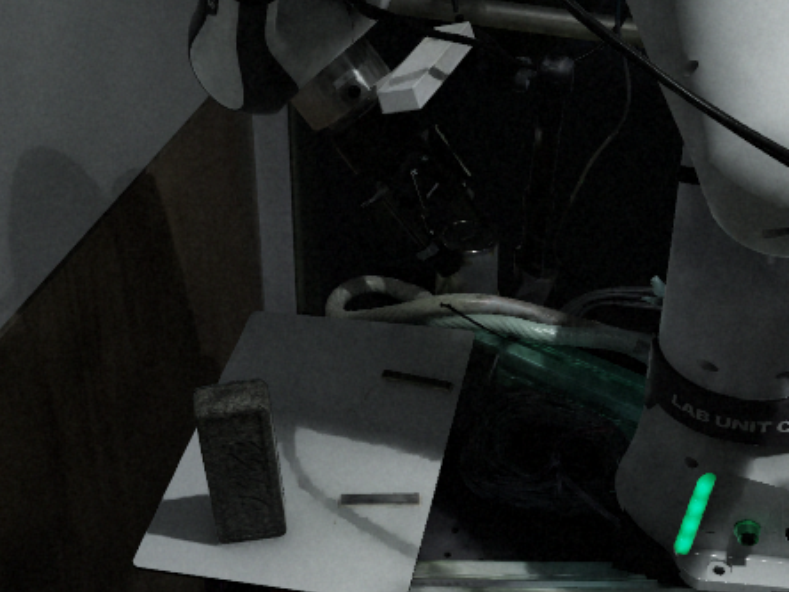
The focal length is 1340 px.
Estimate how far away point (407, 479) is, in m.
1.005
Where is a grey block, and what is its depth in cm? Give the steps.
Location: (235, 511)
Endpoints: (204, 466), (278, 455)
Apparent size = √((278 - 204)² + (466 - 455)²) = 75 px
Physical size ≈ 5.1 cm
Distance from the camera = focal length × physical size / apparent size = 1340 × 5.1 / 75 = 91.1 cm
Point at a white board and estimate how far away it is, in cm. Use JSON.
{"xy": [382, 411], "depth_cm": 106.8}
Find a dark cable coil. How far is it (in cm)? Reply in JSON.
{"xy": [493, 464], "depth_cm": 106.4}
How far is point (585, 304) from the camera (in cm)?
125.1
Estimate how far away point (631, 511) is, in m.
0.961
